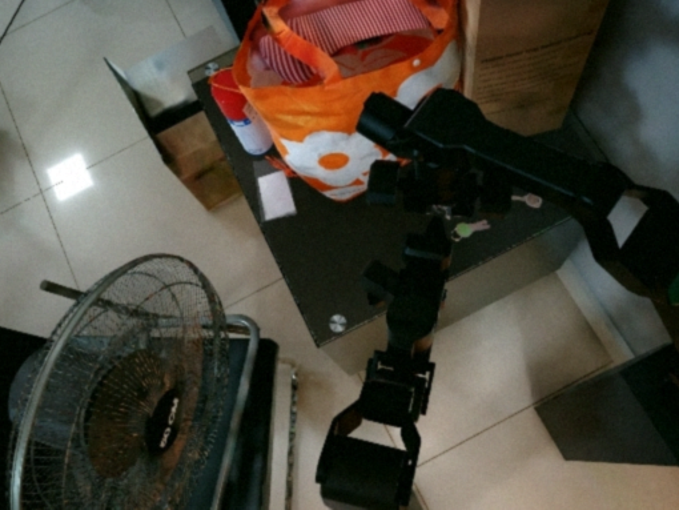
1. Calculate the distance from the white rectangular sheet seen at (280, 197) to the wire fan seen at (136, 336).
383 millimetres
2. distance camera the wire fan seen at (136, 336)
981 millimetres
3. The white rectangular sheet seen at (280, 197) — depth?
1224 millimetres
4. Need to know the nearer one: the surface at (531, 172) or the surface at (171, 396).
the surface at (531, 172)
5. Next: the surface at (587, 248) or the surface at (671, 352), which is closer to the camera?
the surface at (671, 352)
6. How far does the camera sit from the surface at (670, 456)?
886 millimetres
